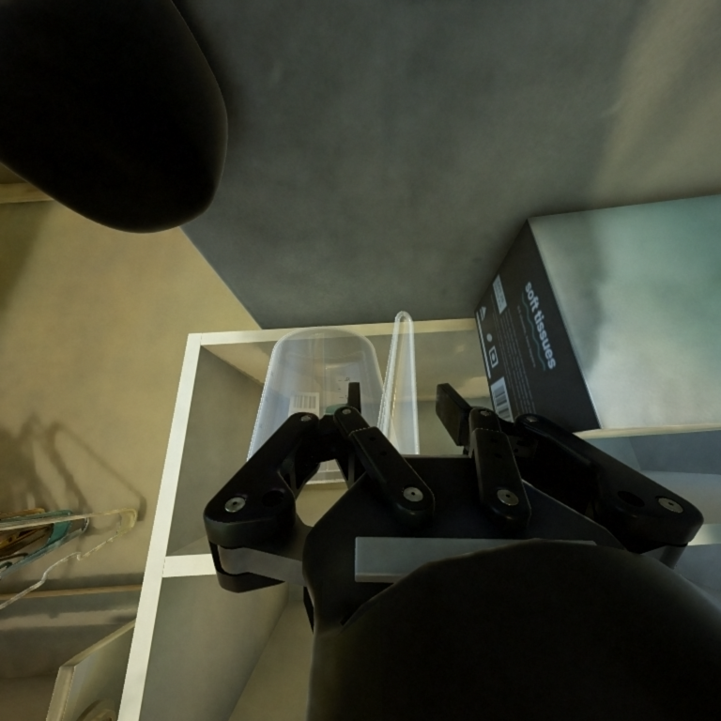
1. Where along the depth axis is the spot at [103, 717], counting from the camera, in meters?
Roughly 0.299 m from the viewpoint.
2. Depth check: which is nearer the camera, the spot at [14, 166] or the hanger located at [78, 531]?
The nearer one is the spot at [14, 166].
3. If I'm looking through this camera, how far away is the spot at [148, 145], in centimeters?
Roughly 6.3 cm.
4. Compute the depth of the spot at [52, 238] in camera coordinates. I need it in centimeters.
It's roughly 81.7 cm from the lens.
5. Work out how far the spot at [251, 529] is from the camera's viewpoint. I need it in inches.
2.7 in from the camera.
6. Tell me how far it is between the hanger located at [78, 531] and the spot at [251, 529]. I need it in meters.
About 0.783 m.
